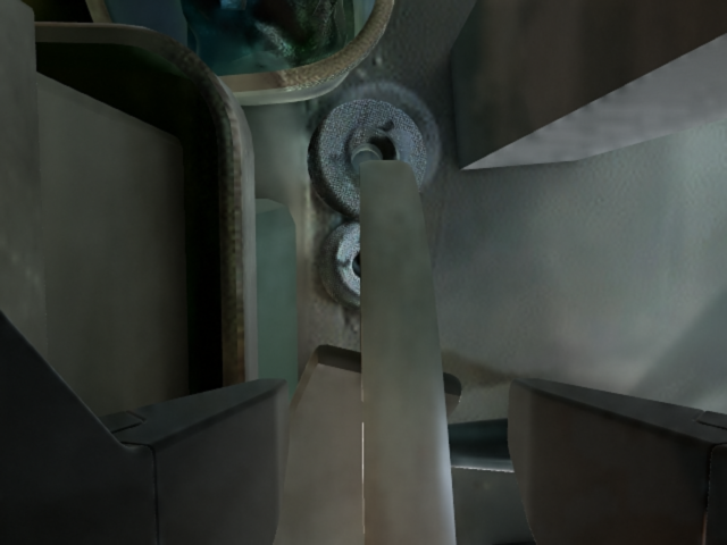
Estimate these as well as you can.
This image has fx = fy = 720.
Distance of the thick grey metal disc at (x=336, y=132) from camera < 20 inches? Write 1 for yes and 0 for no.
0
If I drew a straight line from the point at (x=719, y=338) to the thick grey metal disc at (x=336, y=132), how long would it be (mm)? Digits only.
526
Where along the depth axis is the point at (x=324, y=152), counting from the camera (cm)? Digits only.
78.4
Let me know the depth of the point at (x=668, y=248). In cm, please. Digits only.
86.2
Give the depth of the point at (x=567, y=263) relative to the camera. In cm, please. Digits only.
86.1
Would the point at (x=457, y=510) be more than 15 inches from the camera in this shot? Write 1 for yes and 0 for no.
1
